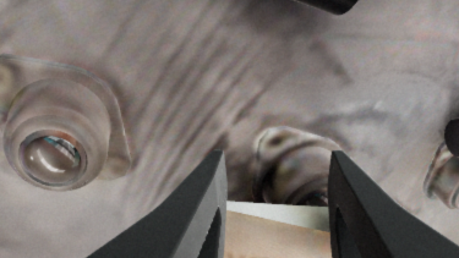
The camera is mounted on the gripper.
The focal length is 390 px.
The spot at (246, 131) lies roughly 14 mm from the fingertips.
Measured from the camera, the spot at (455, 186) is 141 mm away.
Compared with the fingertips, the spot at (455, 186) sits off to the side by 71 mm right.
